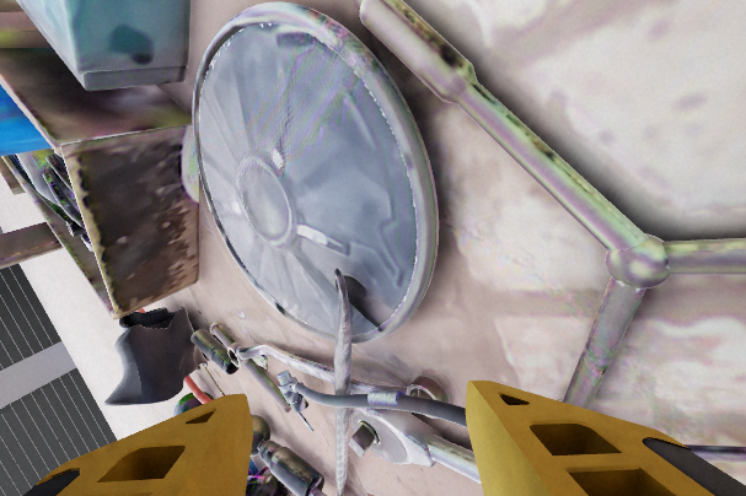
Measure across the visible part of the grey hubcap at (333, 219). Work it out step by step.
Real size ~ 18.8 cm
Opposite edges: (253, 6), (378, 339)
Size in pixels = sqrt((378 - 253)**2 + (339 - 6)**2) = 356 px
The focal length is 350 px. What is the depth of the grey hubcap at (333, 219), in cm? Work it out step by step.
Depth = focal length * real size / size in pixels = 350 * 18.8 / 356 = 18.5 cm
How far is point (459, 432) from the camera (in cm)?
22.3
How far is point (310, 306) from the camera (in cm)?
23.9
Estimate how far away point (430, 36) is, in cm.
13.1
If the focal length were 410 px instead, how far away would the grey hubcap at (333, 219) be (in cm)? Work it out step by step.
Depth = focal length * real size / size in pixels = 410 * 18.8 / 356 = 21.7 cm
